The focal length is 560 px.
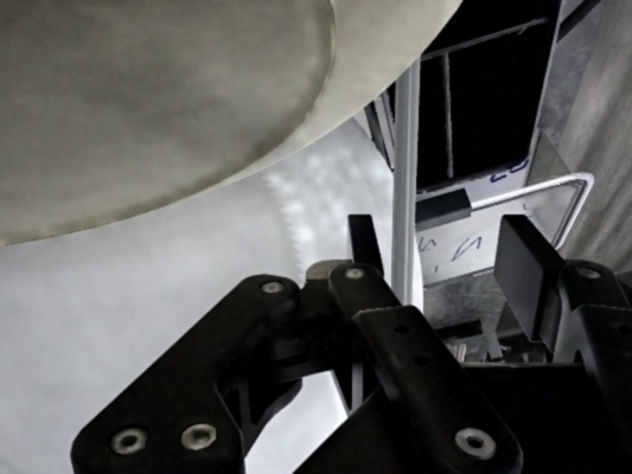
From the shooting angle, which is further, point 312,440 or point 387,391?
point 312,440

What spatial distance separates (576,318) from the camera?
4.12 inches

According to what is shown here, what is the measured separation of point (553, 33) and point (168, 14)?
0.472ft

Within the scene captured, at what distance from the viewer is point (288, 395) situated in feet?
0.406

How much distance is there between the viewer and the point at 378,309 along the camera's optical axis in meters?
0.103

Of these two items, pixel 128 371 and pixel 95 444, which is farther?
pixel 128 371

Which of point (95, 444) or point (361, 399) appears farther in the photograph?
point (361, 399)

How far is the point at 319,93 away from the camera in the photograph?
11.3 cm

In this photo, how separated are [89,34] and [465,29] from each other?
5.43 inches

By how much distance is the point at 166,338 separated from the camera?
0.669 feet

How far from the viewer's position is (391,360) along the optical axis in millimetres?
88

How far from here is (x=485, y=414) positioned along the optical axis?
0.251 feet

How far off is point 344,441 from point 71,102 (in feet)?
0.232

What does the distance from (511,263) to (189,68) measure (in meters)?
0.104

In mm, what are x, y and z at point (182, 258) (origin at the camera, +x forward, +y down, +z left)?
(207, 8, 49)

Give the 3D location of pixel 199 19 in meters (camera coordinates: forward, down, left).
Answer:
(0.082, -0.032, 0.017)

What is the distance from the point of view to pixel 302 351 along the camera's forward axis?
0.402 ft
